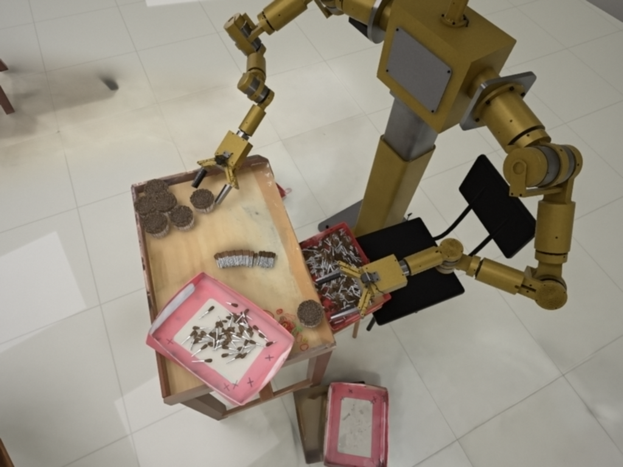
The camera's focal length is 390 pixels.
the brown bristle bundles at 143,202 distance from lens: 1.2 m
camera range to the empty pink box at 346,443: 1.5 m
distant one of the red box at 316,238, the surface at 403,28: the red box at 316,238
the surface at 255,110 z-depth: 1.2 m
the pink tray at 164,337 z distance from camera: 1.0 m
